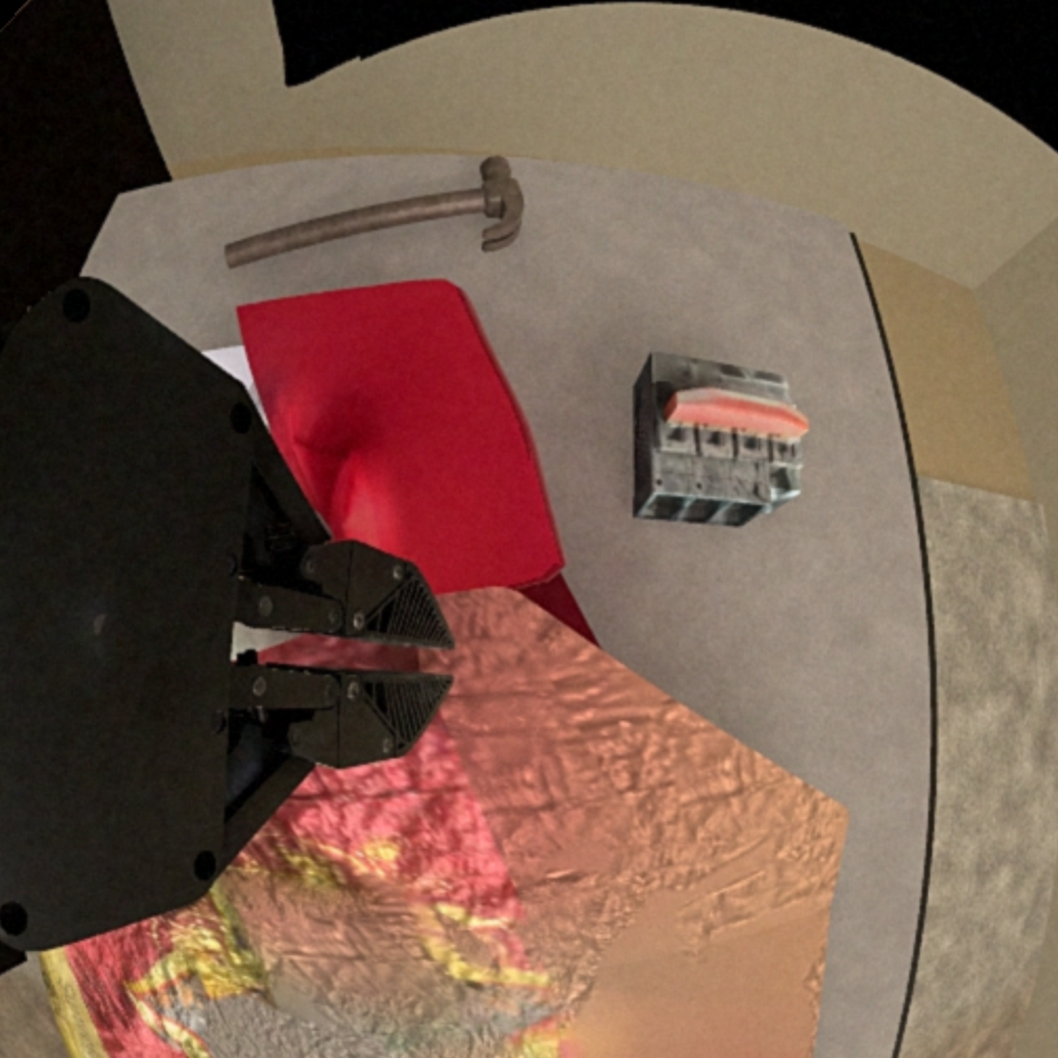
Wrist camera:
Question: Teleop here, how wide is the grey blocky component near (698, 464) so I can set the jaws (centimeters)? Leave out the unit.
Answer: 11.2

